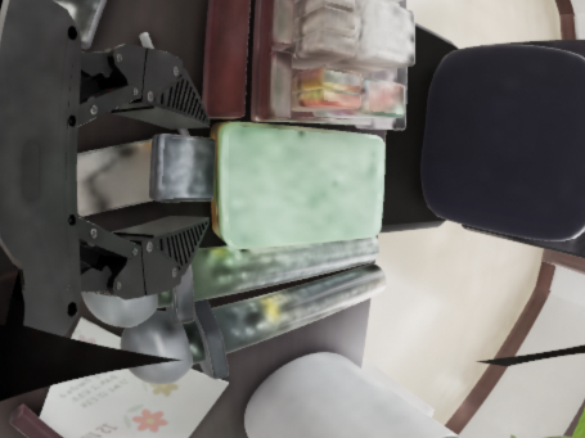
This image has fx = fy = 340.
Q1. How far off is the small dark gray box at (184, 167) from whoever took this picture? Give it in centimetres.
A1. 20.9 cm

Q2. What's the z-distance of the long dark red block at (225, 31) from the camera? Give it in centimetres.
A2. 20.2 cm

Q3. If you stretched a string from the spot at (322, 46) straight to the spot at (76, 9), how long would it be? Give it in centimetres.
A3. 16.0 cm

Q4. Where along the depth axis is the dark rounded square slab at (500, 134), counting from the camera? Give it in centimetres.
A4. 50.2 cm

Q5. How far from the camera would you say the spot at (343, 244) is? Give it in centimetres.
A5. 28.2 cm

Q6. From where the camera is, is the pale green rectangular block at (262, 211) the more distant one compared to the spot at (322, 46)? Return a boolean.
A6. true

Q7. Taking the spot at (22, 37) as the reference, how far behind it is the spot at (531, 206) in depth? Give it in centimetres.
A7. 43.4 cm

